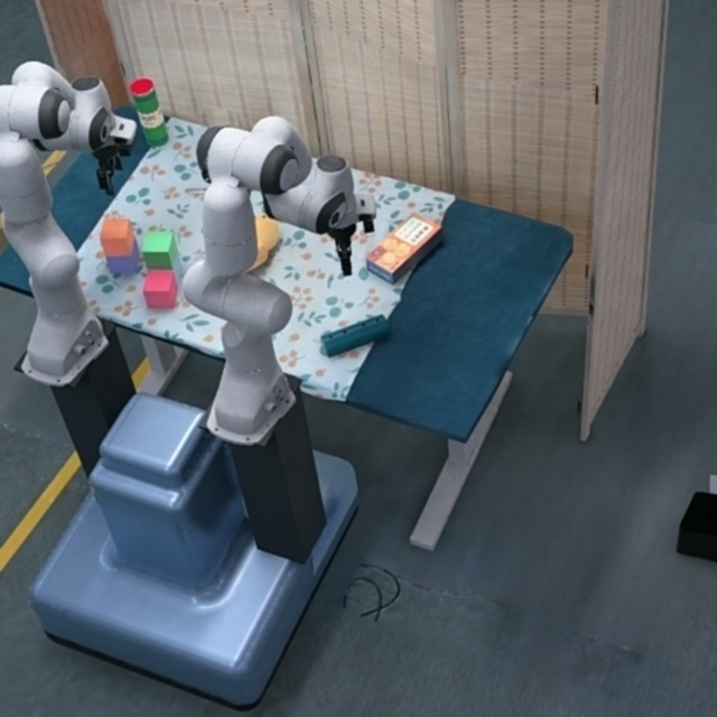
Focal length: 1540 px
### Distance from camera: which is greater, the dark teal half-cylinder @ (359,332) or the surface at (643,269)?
The surface at (643,269).

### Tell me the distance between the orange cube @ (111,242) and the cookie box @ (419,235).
0.81 m.

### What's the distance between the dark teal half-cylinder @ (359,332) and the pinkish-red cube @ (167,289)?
0.52 m.

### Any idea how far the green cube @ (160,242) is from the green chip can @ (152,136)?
0.52 m.

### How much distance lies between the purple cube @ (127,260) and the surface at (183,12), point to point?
0.79 m.

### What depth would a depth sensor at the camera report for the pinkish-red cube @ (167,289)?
3.97 m.

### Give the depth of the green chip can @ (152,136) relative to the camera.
4.38 m.

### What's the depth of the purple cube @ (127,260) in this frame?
4.08 m.

